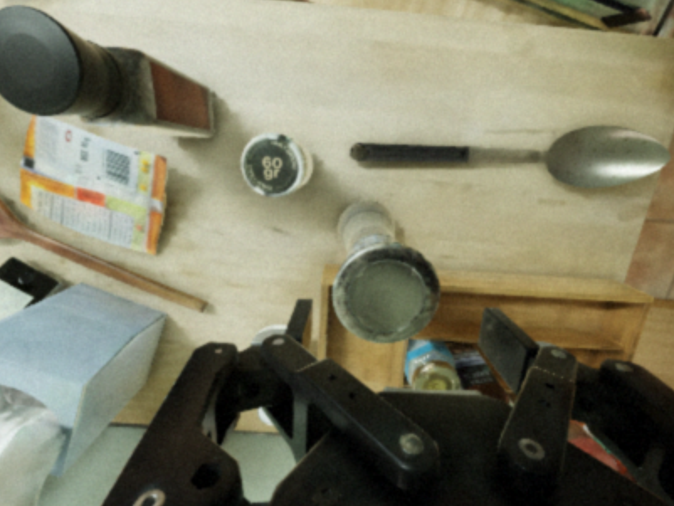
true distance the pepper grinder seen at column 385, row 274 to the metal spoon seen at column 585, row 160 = 0.307 m
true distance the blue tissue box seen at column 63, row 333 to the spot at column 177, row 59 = 0.297 m
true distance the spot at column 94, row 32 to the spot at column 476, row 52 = 0.388 m
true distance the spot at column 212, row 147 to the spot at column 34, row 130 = 0.161 m
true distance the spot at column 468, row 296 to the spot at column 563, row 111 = 0.229 m
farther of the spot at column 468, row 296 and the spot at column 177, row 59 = the spot at column 468, row 296
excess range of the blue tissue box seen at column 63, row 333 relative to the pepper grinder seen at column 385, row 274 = 0.138 m
